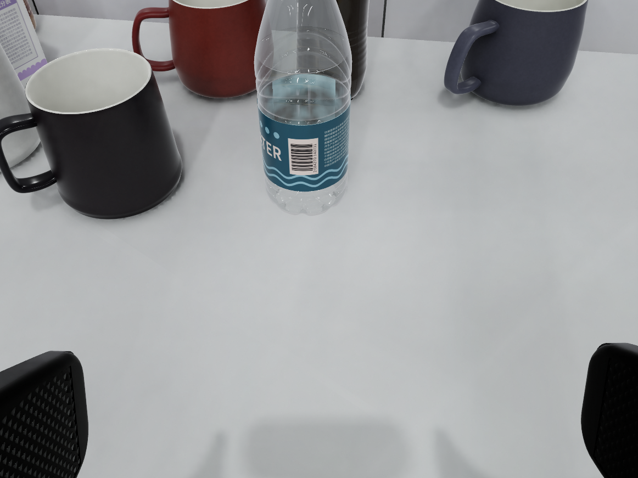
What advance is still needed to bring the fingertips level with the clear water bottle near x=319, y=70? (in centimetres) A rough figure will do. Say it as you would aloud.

twenty-two centimetres

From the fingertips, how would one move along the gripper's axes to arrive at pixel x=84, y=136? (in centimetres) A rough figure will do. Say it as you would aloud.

left: fourteen centimetres, up: four centimetres and forward: twenty-six centimetres

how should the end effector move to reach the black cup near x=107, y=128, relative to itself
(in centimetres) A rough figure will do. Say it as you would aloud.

left: twelve centimetres, up: four centimetres and forward: twenty-six centimetres

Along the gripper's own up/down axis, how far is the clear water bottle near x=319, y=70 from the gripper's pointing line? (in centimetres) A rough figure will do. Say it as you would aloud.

up: eight centimetres

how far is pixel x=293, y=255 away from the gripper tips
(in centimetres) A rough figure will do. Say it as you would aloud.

twenty-six centimetres

